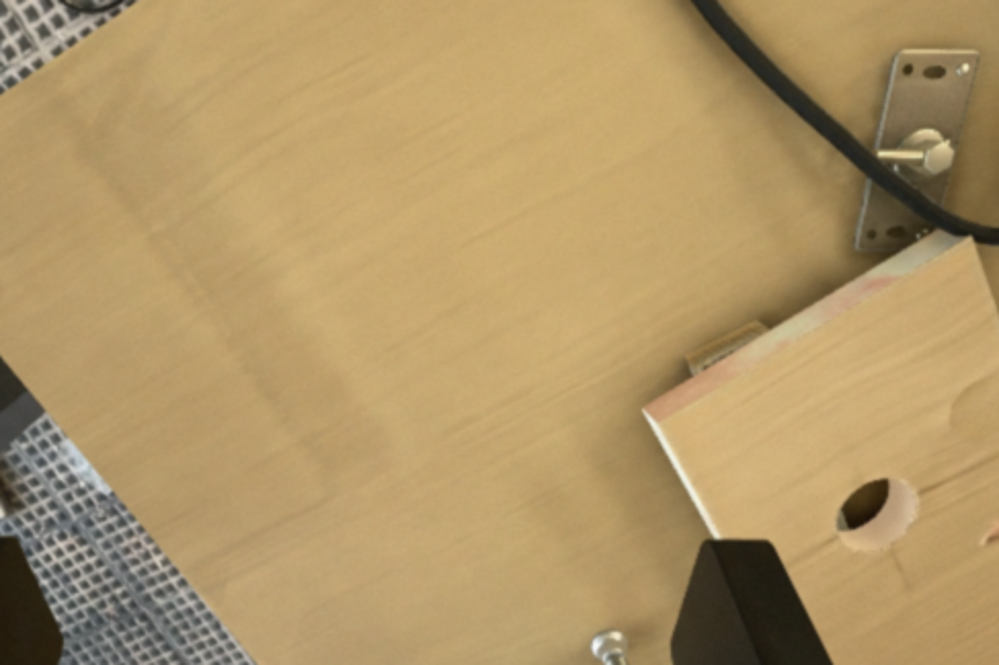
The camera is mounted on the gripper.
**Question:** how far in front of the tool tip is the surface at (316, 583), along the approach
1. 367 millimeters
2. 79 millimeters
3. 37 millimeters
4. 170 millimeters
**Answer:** 4

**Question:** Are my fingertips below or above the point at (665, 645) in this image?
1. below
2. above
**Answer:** 2

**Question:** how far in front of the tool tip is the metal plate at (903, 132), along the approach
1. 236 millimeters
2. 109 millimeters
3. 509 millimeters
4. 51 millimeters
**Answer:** 1

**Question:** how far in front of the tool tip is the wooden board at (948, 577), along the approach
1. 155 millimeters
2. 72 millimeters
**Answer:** 1

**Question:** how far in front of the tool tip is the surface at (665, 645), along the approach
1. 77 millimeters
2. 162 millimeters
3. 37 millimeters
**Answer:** 2

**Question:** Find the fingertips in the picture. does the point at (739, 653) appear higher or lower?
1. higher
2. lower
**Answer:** 2

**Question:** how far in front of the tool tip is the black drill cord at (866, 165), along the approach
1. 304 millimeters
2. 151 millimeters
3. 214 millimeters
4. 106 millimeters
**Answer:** 3

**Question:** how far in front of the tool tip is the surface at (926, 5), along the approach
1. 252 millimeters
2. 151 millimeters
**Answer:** 1

